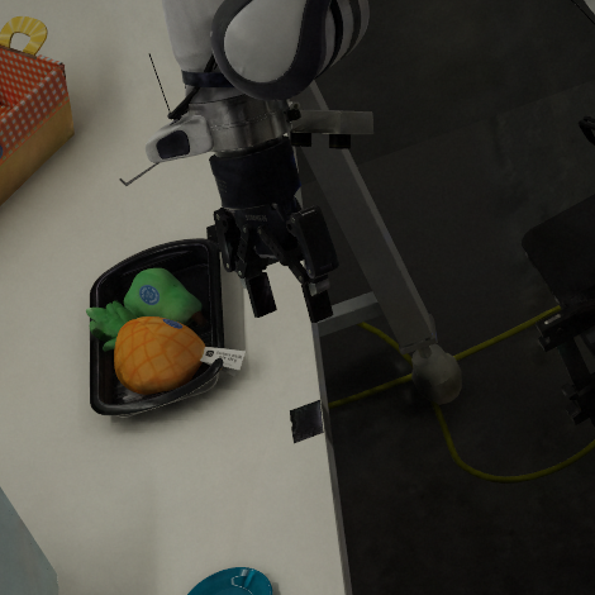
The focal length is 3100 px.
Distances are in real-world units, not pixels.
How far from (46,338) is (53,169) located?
0.978ft

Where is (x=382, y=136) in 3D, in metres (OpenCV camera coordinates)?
(0.130, -0.246, 4.732)

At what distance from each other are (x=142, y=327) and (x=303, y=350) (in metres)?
0.17

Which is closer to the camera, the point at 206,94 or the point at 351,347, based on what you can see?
the point at 206,94

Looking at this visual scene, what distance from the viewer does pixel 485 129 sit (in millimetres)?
4648

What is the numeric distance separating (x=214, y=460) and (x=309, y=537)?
178mm

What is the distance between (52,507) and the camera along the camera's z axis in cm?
319.3

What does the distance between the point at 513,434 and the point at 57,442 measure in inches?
41.00

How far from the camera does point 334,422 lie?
4307mm

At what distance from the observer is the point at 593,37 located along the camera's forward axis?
471.1 centimetres

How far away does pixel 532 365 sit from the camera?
4.24 meters

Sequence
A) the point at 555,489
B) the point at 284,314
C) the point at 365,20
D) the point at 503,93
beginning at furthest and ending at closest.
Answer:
the point at 503,93, the point at 555,489, the point at 284,314, the point at 365,20

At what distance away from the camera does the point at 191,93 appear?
2.74 metres

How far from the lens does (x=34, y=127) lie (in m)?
3.60

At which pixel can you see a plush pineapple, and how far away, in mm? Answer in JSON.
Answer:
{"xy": [167, 366], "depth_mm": 3196}

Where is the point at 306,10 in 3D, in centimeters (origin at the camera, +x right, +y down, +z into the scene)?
(0.8, -23.9, 259.1)

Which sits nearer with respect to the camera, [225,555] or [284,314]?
[225,555]

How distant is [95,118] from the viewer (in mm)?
3666
